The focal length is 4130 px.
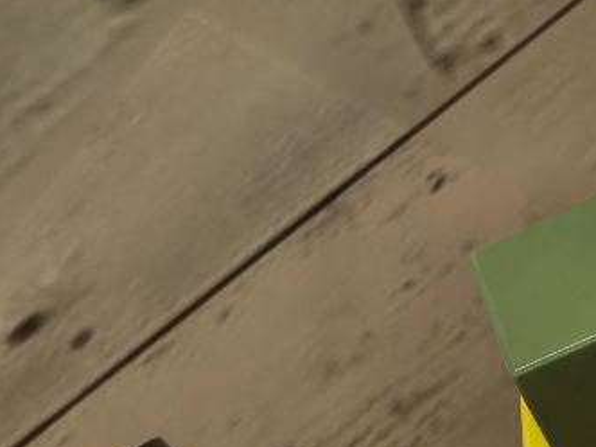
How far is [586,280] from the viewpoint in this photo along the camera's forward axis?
0.654 meters

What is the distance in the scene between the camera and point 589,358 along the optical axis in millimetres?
648

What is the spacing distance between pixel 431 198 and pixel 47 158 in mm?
83

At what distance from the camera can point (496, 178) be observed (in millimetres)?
746

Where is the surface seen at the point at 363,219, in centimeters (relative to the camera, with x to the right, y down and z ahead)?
(1.2, -0.1, 73.3)

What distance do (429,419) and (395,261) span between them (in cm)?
3.8

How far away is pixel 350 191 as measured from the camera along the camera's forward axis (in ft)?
2.391

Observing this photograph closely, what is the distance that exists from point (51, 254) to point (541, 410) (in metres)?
0.096

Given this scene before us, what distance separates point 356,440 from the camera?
2.489 ft

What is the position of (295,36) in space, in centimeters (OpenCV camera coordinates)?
(0.0, -3.2, 70.5)

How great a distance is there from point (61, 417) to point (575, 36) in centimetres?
11.5

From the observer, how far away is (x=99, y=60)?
685 mm

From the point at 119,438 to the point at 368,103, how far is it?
7.4 cm

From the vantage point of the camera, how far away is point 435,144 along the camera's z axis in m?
0.734

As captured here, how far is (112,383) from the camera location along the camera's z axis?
0.721 metres

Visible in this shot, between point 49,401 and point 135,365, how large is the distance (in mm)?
17

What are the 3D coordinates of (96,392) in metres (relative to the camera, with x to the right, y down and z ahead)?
(-0.035, 0.029, 0.720)

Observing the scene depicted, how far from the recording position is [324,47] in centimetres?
71.0
